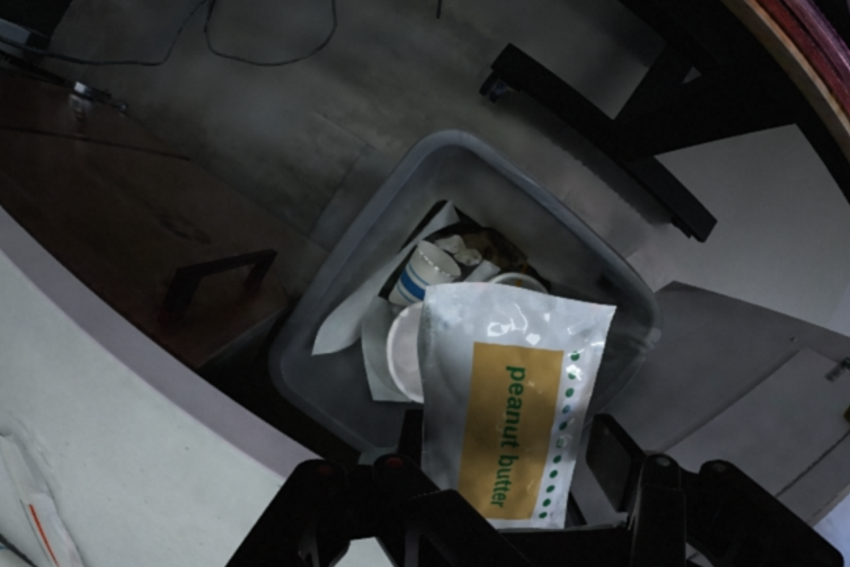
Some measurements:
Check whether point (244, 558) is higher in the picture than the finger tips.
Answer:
no
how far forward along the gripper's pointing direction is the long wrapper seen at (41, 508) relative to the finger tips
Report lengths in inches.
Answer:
1 inch
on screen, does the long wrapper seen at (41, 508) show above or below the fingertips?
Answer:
below
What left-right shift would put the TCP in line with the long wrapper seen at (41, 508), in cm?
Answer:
31 centimetres left
